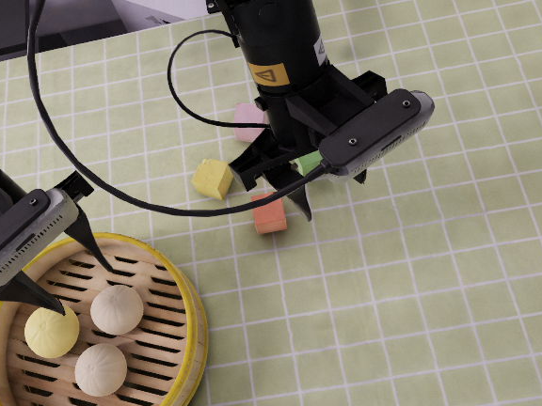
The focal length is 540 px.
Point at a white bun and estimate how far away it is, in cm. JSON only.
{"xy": [110, 310], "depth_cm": 54.1}
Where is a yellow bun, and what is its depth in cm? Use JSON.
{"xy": [56, 330], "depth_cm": 54.5}
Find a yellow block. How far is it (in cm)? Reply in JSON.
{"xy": [211, 181], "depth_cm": 61.5}
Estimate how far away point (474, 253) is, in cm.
58.2
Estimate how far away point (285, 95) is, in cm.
37.2
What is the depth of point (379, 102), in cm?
36.1
